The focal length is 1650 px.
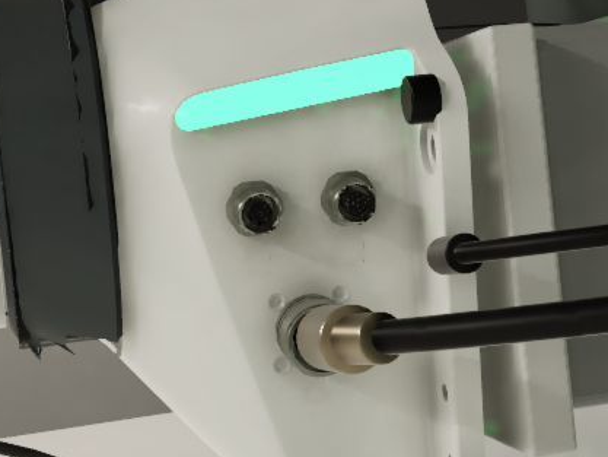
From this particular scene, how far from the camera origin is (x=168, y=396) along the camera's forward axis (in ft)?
1.803

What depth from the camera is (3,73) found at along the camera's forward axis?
0.509 m

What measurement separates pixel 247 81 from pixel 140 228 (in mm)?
57

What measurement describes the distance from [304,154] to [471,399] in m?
0.092

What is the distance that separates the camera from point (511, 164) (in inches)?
19.95

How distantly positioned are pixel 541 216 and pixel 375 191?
5.3cm

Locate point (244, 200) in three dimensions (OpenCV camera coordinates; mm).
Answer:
(-18, -8, 499)

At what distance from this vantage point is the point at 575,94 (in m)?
0.528

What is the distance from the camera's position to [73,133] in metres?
0.507

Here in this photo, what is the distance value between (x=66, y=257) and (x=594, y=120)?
0.174m

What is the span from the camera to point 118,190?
513 millimetres

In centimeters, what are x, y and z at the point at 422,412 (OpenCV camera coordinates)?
(3.8, 5.9, 53.4)

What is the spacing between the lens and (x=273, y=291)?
51.7 centimetres

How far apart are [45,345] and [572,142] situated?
7.41 inches

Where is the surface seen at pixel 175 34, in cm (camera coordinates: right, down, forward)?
(-4.1, -6.1, 52.3)

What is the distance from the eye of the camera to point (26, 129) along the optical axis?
505 millimetres

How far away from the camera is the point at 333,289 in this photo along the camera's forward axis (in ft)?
1.710

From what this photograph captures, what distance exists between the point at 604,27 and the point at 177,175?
0.484 ft
